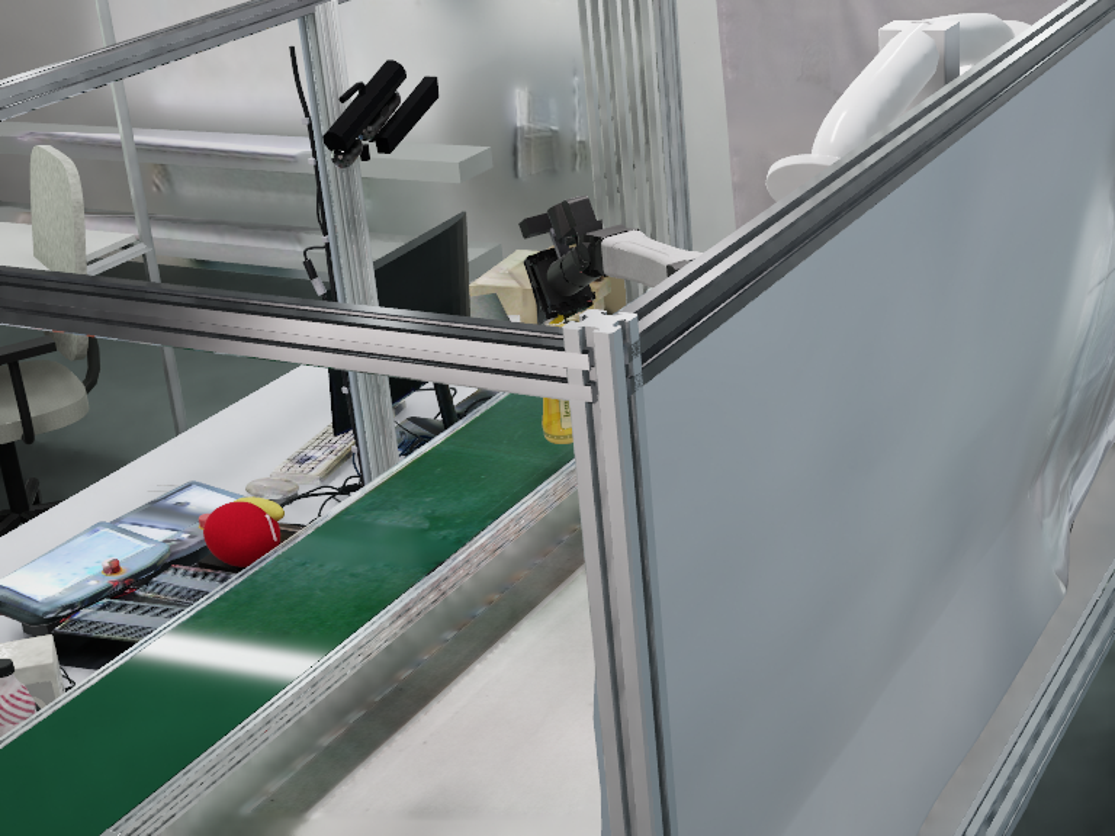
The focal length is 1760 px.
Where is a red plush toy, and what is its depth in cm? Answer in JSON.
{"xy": [248, 540], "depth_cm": 309.0}
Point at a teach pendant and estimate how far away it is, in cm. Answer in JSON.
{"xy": [76, 559], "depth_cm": 313.9}
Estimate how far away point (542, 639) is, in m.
2.76
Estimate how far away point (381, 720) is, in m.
2.58
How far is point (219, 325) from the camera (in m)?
1.38
